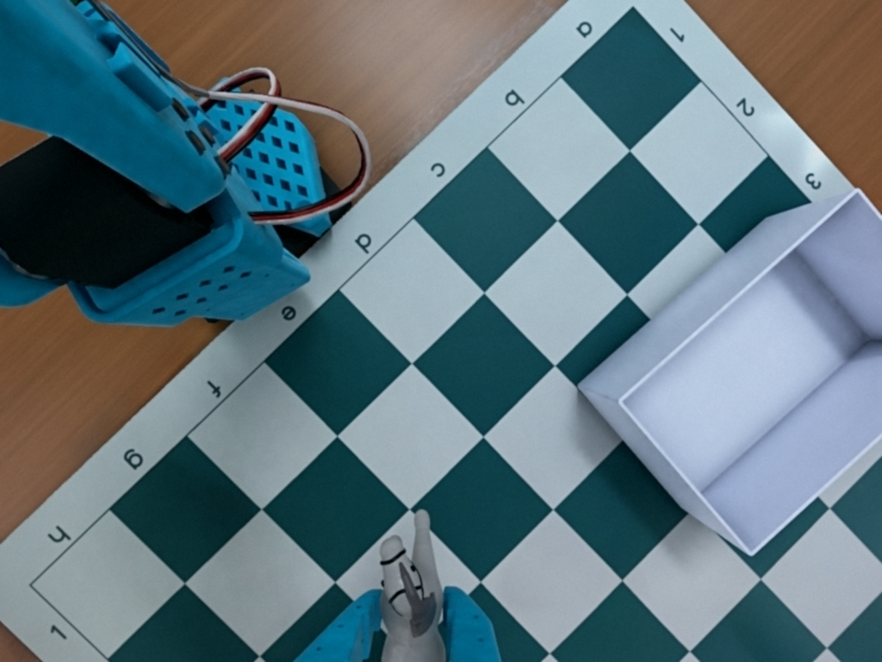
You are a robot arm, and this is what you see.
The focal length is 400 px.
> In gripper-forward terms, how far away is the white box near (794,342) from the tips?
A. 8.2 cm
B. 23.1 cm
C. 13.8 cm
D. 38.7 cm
A
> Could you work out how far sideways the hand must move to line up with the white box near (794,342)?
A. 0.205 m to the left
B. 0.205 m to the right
B
